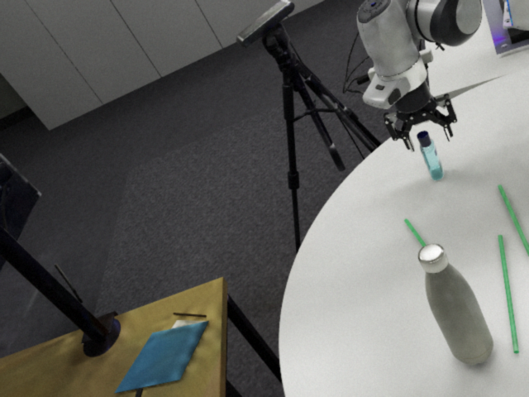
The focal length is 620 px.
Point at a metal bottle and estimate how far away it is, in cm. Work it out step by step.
Location: (461, 308)
Opposite edges: (437, 324), (479, 306)
Span in the image = sqrt((479 - 437)**2 + (324 - 306)**2) = 46 px
Real span ~ 6.8 cm
Depth = focal length * real span / span in the image = 620 * 6.8 / 46 = 91.7 cm
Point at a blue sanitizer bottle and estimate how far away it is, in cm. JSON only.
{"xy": [435, 168], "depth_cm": 133.1}
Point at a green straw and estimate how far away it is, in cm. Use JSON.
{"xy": [520, 233], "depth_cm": 114.6}
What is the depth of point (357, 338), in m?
1.152
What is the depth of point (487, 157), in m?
1.337
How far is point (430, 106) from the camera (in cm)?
125.3
